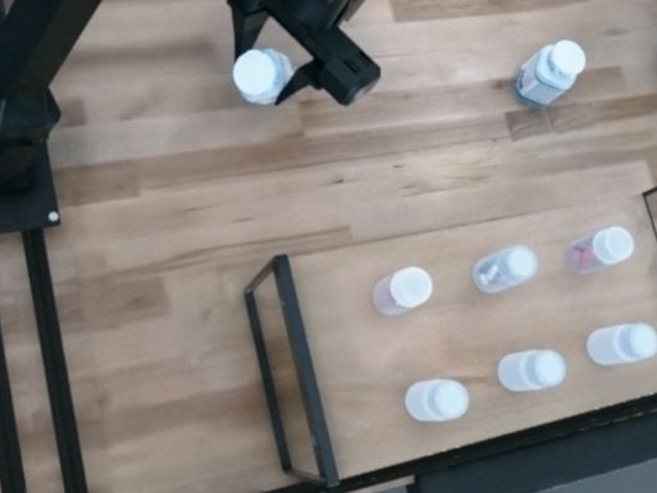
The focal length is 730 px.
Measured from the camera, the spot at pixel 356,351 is 64cm away.
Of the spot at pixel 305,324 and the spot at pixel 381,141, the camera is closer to the spot at pixel 305,324.
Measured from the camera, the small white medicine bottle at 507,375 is 65cm away.
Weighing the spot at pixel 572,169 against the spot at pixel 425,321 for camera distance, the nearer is the spot at pixel 425,321.
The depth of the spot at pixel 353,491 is 74cm.
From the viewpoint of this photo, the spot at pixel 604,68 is 98cm away.
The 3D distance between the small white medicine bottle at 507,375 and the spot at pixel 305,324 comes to 19cm.
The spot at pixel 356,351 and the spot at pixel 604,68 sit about 57cm from each other.
